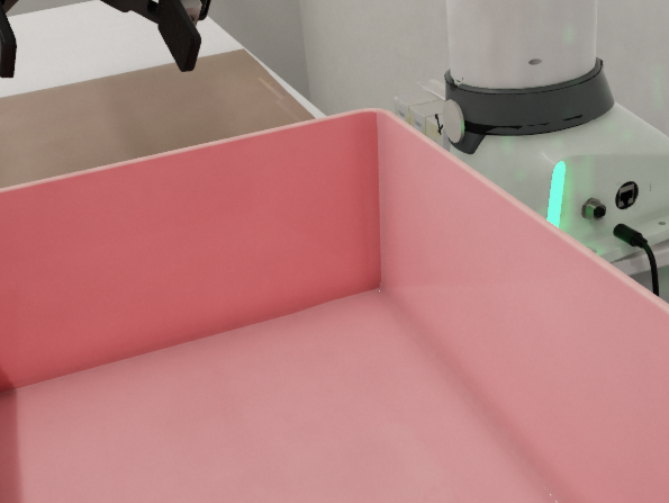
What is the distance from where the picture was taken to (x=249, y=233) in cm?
47.8

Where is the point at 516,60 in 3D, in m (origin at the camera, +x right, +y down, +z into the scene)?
(0.132, -0.139, 0.722)

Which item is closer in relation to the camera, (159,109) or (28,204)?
(28,204)

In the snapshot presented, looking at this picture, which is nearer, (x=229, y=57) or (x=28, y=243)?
(x=28, y=243)

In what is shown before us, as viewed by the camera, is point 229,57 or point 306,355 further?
point 229,57

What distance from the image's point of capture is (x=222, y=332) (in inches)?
19.19

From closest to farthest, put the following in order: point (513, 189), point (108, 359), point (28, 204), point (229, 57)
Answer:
point (28, 204), point (108, 359), point (513, 189), point (229, 57)

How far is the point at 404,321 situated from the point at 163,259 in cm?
12.3

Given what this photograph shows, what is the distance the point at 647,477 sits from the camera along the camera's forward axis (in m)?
0.30

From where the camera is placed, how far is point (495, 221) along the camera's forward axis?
377 mm

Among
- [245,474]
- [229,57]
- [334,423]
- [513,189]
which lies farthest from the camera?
[229,57]

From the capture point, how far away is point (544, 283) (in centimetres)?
34.7

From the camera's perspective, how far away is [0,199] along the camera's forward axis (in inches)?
17.13

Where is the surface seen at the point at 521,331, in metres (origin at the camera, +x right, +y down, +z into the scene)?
(0.070, 0.030, 0.368)

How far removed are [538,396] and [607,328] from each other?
59 mm

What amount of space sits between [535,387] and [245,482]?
0.391 feet

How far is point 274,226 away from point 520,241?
0.513ft

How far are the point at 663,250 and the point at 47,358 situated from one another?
519mm

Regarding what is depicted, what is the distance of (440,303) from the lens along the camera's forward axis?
439 millimetres

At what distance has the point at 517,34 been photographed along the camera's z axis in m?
0.71

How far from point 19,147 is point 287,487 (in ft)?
1.81

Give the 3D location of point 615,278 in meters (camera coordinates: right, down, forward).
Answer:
(0.086, 0.009, 0.303)

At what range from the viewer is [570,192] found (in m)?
0.76
